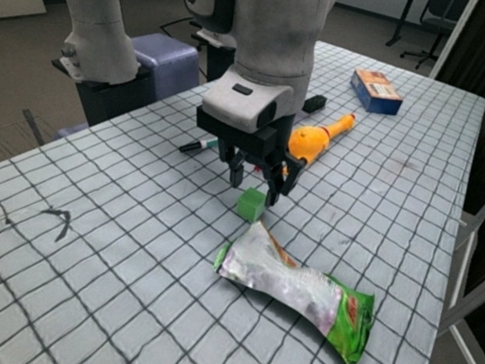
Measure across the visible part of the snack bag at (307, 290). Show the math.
Real size: about 20.1 cm
Edge pixels: (234, 239), (369, 334)
Size in the image = sqrt((369 - 234)^2 + (334 - 239)^2) = 165 px
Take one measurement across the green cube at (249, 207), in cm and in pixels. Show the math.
Real size: about 5.0 cm
Edge pixels: (243, 217), (259, 191)
Size in the image = sqrt((259 - 243)^2 + (217 - 191)^2) = 31 px
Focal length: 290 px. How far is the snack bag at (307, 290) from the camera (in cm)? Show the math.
Depth = focal length * real size / size in the image = 290 * 20.1 / 165 = 35.3 cm
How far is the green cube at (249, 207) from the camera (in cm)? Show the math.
Depth = focal length * real size / size in the image = 290 * 5.0 / 31 = 46.8 cm
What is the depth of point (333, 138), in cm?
69.8
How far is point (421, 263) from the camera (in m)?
0.458
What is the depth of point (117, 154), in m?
0.556
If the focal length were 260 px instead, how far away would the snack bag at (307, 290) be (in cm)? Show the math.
Depth = focal length * real size / size in the image = 260 * 20.1 / 165 = 31.7 cm
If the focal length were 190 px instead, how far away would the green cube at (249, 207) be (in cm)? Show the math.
Depth = focal length * real size / size in the image = 190 * 5.0 / 31 = 30.6 cm
